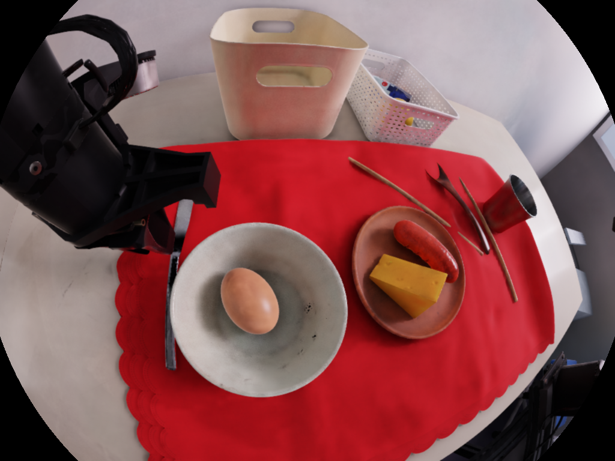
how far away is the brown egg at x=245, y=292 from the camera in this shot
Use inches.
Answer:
5.9 inches
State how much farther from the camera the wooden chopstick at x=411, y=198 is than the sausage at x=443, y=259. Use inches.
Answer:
2.4 inches
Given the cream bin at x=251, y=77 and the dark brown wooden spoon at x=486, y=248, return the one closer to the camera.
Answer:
The cream bin
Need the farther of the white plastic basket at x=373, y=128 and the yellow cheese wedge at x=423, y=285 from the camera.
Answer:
The white plastic basket
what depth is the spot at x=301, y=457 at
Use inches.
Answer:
5.0 inches
